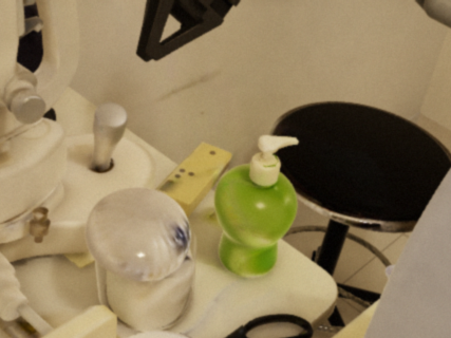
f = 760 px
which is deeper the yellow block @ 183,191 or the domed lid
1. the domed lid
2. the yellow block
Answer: 2
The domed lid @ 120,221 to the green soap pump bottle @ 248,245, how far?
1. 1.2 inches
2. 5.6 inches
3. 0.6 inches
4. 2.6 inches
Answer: 2
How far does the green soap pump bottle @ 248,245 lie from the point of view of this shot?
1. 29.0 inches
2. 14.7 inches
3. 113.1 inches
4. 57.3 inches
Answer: 1
